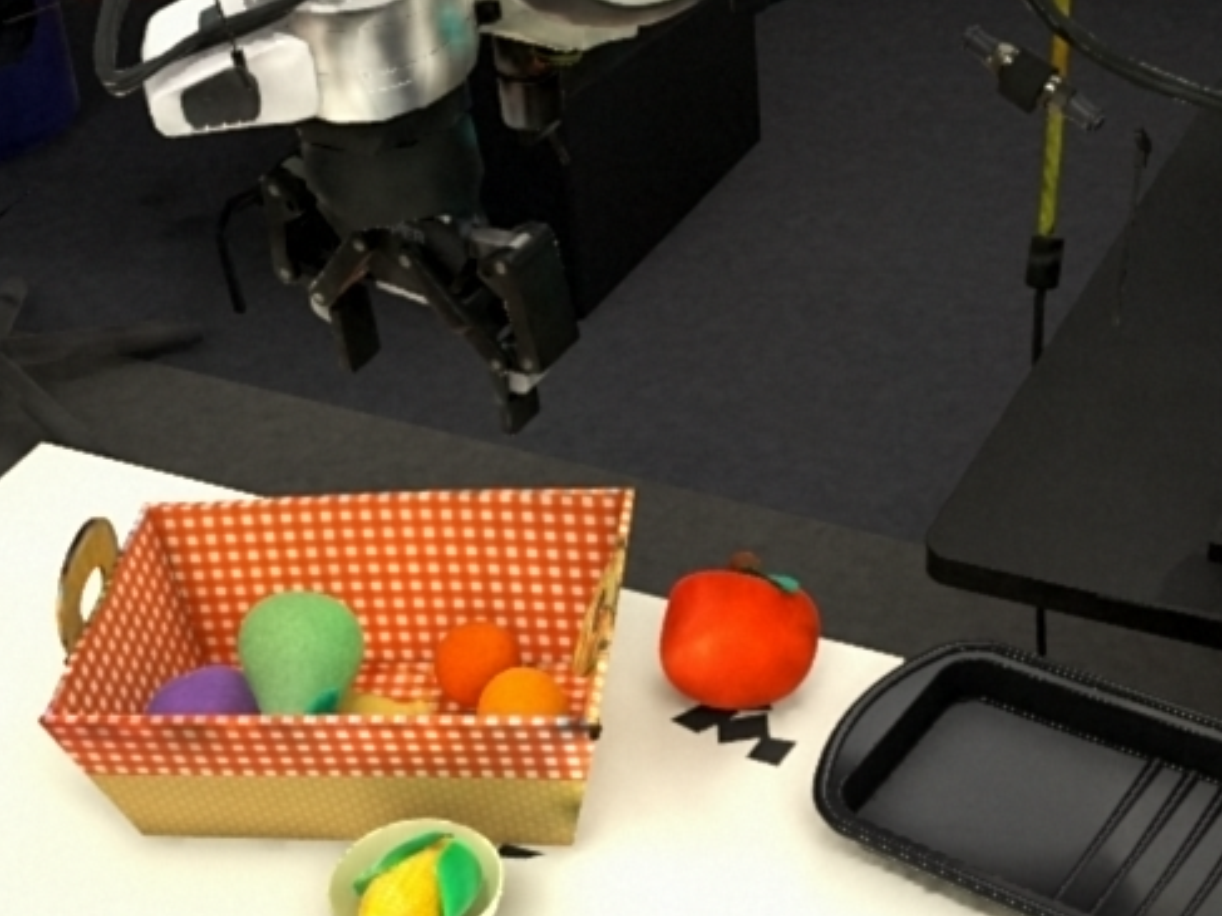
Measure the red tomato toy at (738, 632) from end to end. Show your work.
Real span ~ 7.9 cm
Endpoints: (665, 608), (814, 658)
Span in the image = sqrt((814 - 665)**2 + (658 - 608)**2) = 157 px
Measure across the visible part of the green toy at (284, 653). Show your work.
Real span ~ 6.2 cm
Endpoints: (238, 653), (363, 653)
Span in the image = 363 - 238 = 125 px
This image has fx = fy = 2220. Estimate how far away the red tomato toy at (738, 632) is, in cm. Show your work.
Distance from the camera = focal length * real span / span in the image = 2220 * 7.9 / 157 = 111.7 cm
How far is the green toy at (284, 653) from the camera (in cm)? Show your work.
Distance from the camera = focal length * real span / span in the image = 2220 * 6.2 / 125 = 110.1 cm
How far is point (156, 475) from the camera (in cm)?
138.3
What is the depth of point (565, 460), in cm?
271.1
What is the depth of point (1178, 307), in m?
1.334
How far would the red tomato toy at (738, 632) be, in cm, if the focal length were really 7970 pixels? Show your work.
Distance from the camera = focal length * real span / span in the image = 7970 * 7.9 / 157 = 401.0 cm
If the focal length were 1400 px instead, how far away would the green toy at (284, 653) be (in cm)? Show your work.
Distance from the camera = focal length * real span / span in the image = 1400 * 6.2 / 125 = 69.4 cm
